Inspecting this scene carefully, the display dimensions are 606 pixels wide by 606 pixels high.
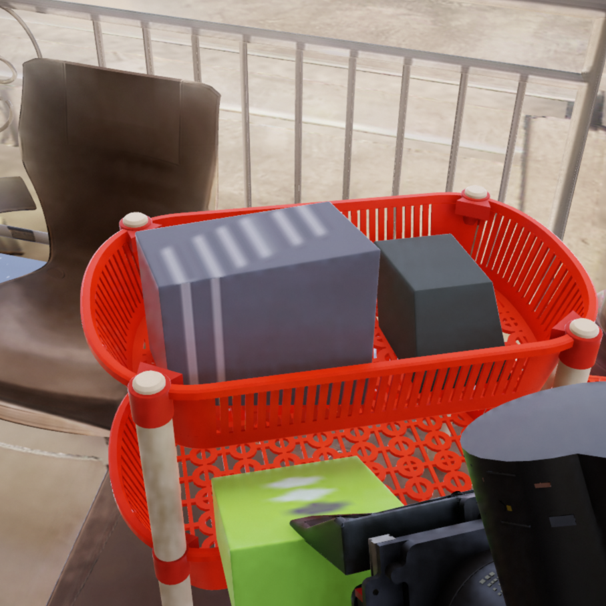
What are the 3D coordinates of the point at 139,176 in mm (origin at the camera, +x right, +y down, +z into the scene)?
(-302, -235, 1539)

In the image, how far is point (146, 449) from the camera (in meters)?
0.476

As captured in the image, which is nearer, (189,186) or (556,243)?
(556,243)

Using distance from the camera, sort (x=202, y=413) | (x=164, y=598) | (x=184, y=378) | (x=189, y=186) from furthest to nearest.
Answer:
1. (x=189, y=186)
2. (x=164, y=598)
3. (x=184, y=378)
4. (x=202, y=413)

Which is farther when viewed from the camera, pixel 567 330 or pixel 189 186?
pixel 189 186

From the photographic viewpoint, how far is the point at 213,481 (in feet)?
1.592

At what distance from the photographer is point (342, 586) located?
0.374 meters

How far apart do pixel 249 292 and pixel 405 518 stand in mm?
198

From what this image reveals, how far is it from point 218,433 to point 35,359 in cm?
94.0

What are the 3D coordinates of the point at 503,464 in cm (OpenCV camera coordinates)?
(5.1, 4.1, 20.7)

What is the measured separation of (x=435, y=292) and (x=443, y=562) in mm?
280

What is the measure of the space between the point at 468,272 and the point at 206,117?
926mm

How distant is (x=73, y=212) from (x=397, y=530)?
140.7 centimetres

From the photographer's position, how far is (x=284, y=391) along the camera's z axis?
0.480m

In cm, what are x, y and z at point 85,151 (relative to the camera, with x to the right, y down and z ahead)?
(-40.0, -28.0, 154.1)

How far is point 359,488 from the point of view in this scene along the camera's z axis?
1.452ft

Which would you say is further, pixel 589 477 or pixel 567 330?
pixel 567 330

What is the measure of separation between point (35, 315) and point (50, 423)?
234 mm

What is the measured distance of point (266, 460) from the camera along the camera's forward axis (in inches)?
27.16

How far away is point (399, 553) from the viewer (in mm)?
306

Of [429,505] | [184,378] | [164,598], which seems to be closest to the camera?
[429,505]

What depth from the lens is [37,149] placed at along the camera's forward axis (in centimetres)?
154.3

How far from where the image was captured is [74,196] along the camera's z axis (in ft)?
5.248
